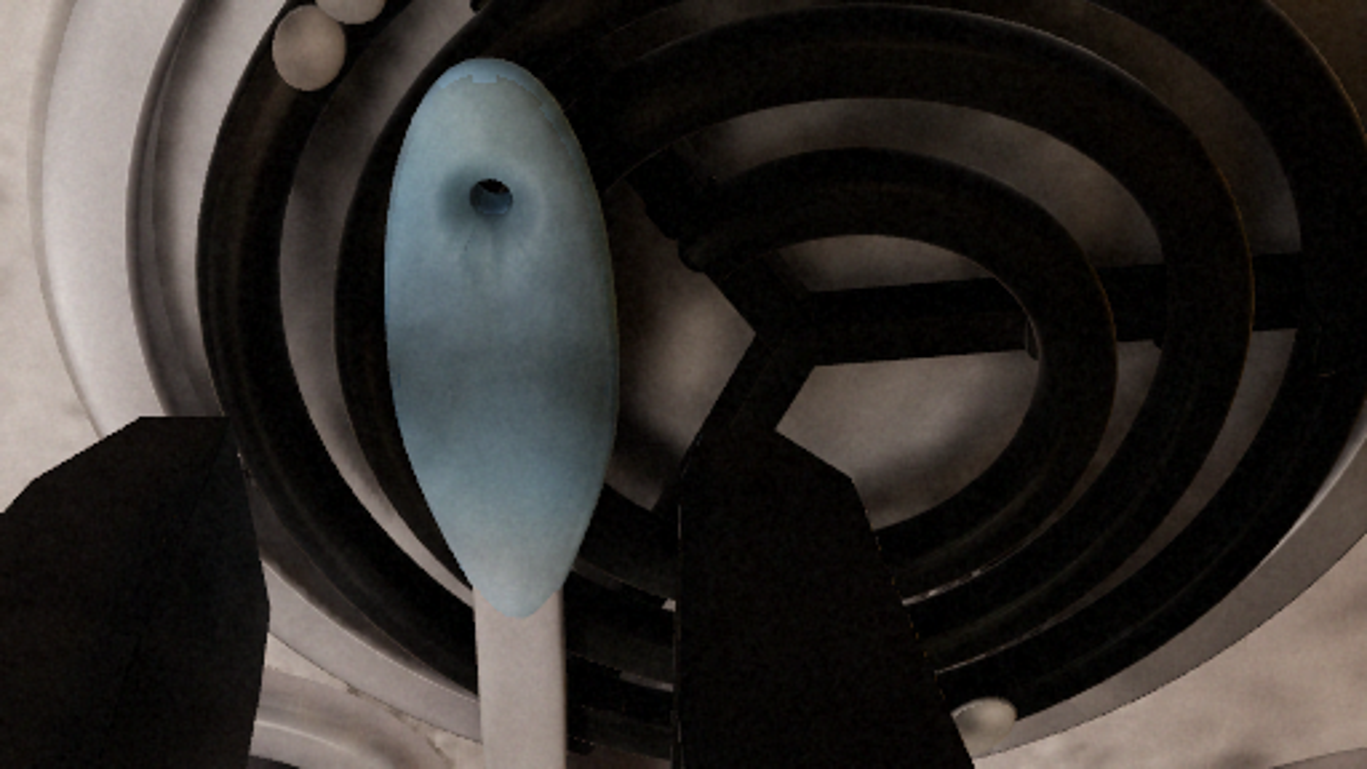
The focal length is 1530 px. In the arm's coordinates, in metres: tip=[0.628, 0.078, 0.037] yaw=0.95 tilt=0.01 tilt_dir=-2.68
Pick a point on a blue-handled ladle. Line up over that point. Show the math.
Blue-handled ladle: pixel (500, 327)
Going straight down, the gripper lands at: (485, 436)
Gap right in the image ≈ 0.003 m
Gap up in the image ≈ 0.012 m
Image right, in the arm's axes = (cos(yaw), sin(yaw)) = (cos(0.95), sin(0.95)) = (0.582, 0.813)
Image up, in the arm's axes = (-sin(yaw), cos(yaw)) = (-0.813, 0.582)
Move = gap right × image right + gap up × image up = 0.003 × (0.582, 0.813) + 0.012 × (-0.813, 0.582) = (-0.008, 0.009) m
Goal = tip + move = (0.628, 0.078) + (-0.008, 0.009) = (0.620, 0.087) m
Distance to move = √((-0.008)² + 0.009²) = 0.012 m
Lined up before the move (within 0.02 m)? 0.012 < 0.02, so yes
